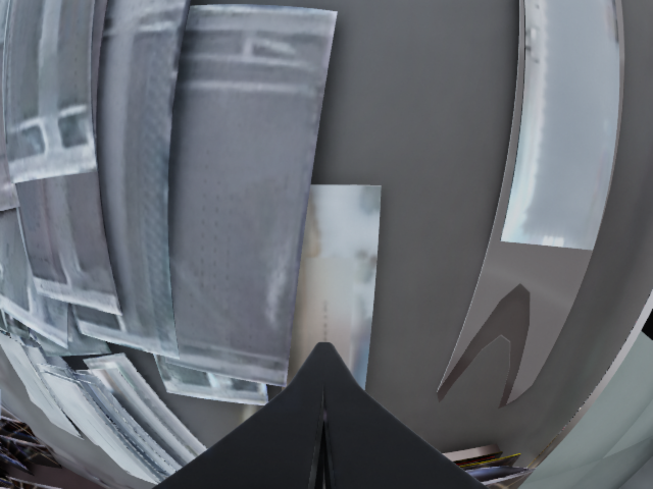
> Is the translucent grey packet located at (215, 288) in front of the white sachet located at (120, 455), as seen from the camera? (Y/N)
Y
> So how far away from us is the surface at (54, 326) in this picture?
10 centimetres
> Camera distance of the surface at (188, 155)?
8 centimetres
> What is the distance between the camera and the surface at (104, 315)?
10 centimetres
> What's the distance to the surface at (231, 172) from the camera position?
8 centimetres
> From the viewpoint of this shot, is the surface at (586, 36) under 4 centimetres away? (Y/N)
N
